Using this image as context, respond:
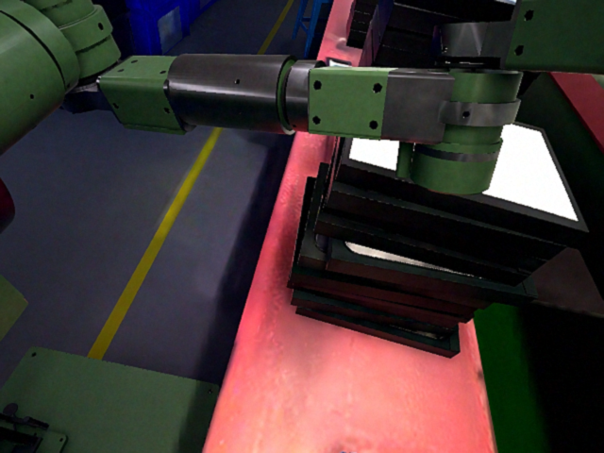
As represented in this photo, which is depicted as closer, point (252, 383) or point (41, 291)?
point (252, 383)

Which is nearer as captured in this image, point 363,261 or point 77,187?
point 363,261

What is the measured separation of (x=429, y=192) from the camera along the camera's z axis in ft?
1.235

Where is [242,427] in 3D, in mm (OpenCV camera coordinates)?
(-86, 287, 472)

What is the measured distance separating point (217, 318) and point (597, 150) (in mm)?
1501

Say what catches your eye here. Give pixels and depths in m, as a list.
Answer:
- black tray [373,289]: 0.489 m

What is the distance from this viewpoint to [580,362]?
63.5 centimetres

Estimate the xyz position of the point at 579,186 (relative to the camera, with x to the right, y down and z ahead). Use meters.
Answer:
(0.848, -0.122, 1.007)

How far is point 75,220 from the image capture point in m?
1.424

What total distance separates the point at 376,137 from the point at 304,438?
0.438 meters

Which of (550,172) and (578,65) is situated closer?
(578,65)

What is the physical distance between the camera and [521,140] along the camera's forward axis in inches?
18.36

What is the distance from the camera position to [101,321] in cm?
118.3

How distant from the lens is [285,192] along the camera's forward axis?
777mm

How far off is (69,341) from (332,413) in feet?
3.457

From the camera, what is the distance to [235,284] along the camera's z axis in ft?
4.448

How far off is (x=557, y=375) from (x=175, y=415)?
84.3 centimetres

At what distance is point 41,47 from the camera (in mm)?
272
